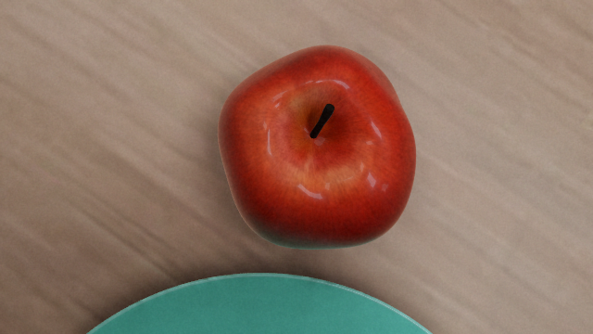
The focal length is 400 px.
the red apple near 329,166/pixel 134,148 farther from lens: Pixel 134,148.
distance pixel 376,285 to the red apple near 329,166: 3.5 inches.
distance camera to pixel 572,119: 7.8 inches.
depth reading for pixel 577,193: 7.7 inches.
